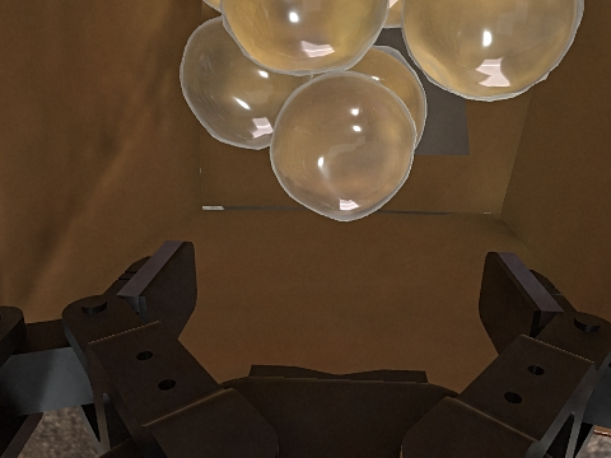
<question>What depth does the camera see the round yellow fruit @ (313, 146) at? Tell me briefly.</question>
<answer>The estimated depth of the round yellow fruit @ (313, 146) from the camera is 9.3 inches.</answer>
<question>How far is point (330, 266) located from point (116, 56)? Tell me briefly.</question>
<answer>Measured in 3D, the distance from point (330, 266) to point (116, 56) is 6.6 inches.</answer>
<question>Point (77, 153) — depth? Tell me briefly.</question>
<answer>Point (77, 153) appears at a camera distance of 9.5 inches.</answer>
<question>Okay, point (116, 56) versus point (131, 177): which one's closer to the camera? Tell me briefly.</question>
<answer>Between point (116, 56) and point (131, 177), the one more in the foreground is point (116, 56).</answer>
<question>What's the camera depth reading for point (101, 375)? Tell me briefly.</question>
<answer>Looking through the camera, point (101, 375) is about 3.1 inches away.</answer>
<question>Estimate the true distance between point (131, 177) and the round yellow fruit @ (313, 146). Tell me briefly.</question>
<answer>The distance from point (131, 177) to the round yellow fruit @ (313, 146) is 5.0 inches.</answer>
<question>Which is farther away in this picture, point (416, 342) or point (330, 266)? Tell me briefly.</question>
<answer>Out of point (416, 342) and point (330, 266), the one further from the camera is point (330, 266).</answer>
